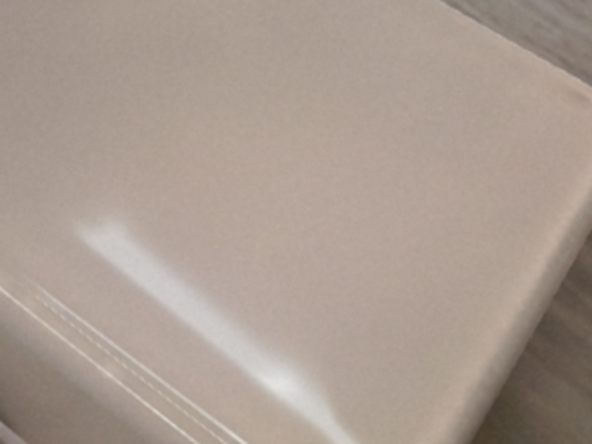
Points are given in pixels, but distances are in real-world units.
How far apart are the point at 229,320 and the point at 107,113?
3.5 cm

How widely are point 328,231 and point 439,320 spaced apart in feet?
0.06

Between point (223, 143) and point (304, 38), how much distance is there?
0.090ft

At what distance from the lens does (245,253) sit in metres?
0.10

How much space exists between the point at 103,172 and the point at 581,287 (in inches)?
4.38

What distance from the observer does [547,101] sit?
0.13m

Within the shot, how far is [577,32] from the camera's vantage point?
0.20 metres

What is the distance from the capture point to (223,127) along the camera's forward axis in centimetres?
11.6

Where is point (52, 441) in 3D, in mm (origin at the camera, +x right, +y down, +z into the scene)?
(-29, 26, 106)

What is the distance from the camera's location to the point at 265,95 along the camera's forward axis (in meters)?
0.12

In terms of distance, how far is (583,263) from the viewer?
0.590ft

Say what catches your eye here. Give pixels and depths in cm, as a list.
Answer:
- beige-pink box [239, 127]: 11.7 cm

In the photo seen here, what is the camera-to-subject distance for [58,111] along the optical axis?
0.11 m

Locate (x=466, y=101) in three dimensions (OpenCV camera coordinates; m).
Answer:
(0.026, -0.018, 0.130)

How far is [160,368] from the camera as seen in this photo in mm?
92
